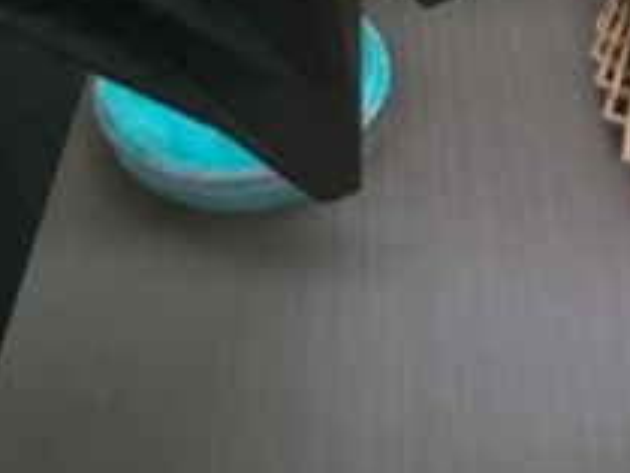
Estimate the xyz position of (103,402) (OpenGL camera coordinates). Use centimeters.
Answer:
(-5.0, -4.1, -25.5)

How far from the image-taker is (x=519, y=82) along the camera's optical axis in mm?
311

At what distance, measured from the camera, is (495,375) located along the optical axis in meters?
0.244

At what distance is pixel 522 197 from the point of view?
280mm

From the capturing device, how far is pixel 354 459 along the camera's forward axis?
0.773 ft

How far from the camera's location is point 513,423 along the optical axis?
0.772 feet

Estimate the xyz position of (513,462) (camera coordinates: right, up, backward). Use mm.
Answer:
(51, -58, -229)

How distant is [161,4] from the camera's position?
0.156 m

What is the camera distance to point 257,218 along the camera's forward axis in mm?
286

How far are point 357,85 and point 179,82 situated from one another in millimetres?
35

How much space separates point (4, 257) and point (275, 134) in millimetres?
458

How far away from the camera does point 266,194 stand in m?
0.280

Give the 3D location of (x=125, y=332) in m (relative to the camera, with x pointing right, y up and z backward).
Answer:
(-0.047, -0.025, -0.267)

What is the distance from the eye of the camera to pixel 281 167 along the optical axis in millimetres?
195
